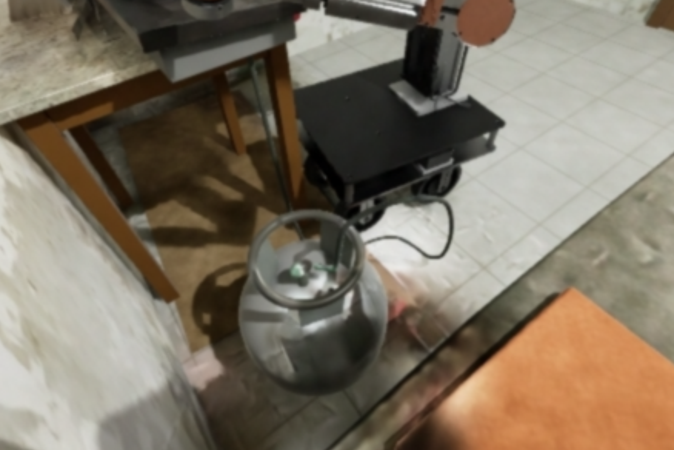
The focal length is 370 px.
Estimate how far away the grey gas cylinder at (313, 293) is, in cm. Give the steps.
True size ≈ 40.7 cm
Edges: (313, 209), (313, 396)
Size in the image = 396 − 209 = 187 px
Distance = focal length × true size / size in the image = 370 × 40.7 / 187 = 80.5 cm
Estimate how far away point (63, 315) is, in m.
0.479
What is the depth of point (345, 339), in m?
0.754
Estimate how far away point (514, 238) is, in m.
1.264
